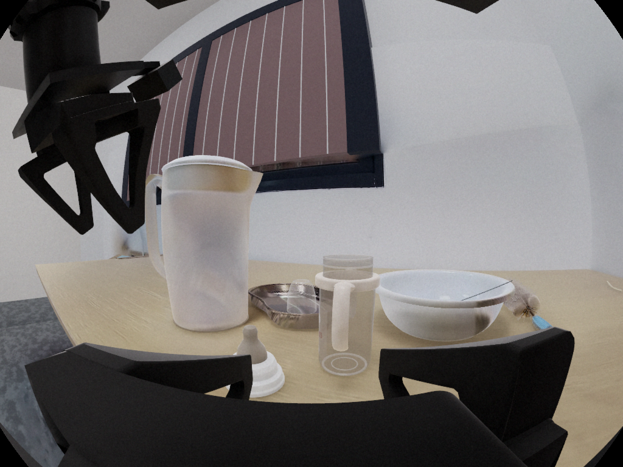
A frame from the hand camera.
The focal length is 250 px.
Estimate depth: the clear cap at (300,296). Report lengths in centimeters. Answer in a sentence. It's roughly 36 cm from the lens.
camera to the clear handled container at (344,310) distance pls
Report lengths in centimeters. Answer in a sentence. The camera is 16 cm from the clear handled container at (344,310).
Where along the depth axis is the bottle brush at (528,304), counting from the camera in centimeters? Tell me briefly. Looks like 25 cm.
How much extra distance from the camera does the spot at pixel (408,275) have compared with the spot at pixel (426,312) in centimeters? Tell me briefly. Looks like 15 cm.
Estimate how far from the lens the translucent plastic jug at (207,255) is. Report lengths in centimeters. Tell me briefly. Approximately 27 cm.
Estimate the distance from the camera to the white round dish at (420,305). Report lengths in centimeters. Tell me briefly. Approximately 23 cm.
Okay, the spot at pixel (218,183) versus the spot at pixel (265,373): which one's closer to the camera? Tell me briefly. Closer: the spot at pixel (265,373)
